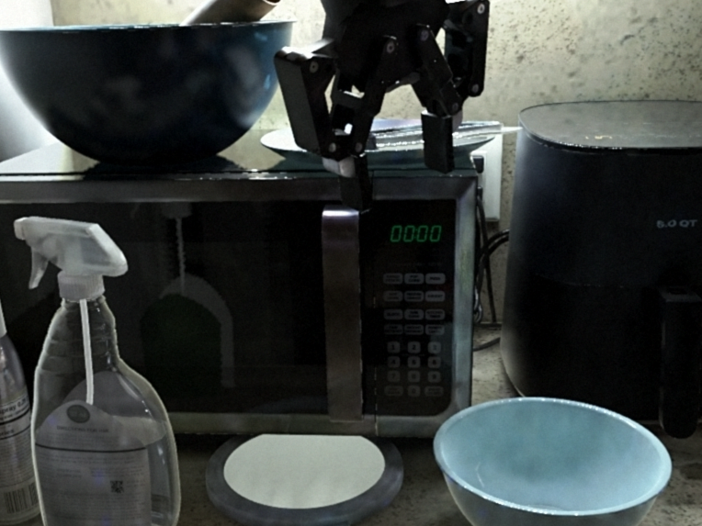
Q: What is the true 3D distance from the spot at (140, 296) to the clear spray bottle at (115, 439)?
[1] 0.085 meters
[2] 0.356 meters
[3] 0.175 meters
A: [3] 0.175 meters
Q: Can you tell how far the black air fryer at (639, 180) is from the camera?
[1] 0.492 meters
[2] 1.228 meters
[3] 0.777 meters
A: [3] 0.777 meters
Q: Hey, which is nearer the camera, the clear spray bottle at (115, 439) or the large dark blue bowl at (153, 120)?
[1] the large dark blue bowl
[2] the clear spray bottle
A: [2] the clear spray bottle
